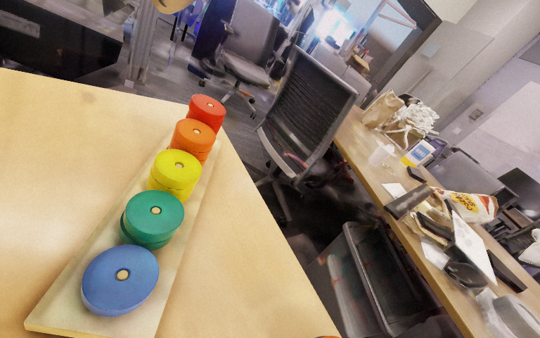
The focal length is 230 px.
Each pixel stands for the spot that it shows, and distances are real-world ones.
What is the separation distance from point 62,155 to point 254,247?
17.9 centimetres

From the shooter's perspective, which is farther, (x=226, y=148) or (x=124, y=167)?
(x=226, y=148)

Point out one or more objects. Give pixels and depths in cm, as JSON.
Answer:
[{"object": "green disc", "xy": [125, 236], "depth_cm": 14.6}, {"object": "blue disc", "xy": [119, 301], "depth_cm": 12.0}, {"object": "yellow disc", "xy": [162, 171], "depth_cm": 16.9}, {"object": "red disc", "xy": [214, 113], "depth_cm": 22.7}, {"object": "orange disc", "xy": [175, 146], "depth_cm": 20.3}]

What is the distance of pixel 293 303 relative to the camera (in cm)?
19.5

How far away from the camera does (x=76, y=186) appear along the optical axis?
0.172 m

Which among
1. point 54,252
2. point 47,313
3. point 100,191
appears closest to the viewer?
point 47,313

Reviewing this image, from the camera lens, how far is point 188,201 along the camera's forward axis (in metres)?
0.201

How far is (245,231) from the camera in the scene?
0.224 metres

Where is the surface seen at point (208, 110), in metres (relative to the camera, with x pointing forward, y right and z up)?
(0.227, -0.062, 0.059)

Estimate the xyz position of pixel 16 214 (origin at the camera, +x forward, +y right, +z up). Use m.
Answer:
(0.141, -0.159, -0.029)

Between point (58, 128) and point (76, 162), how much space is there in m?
0.043

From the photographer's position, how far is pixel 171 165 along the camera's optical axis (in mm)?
178

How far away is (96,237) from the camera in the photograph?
0.474 ft

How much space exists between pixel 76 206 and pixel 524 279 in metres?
1.821

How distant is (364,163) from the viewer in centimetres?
116.2

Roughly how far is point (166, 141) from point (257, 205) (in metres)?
0.122

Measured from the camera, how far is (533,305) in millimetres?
955

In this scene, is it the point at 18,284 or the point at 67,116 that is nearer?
the point at 18,284
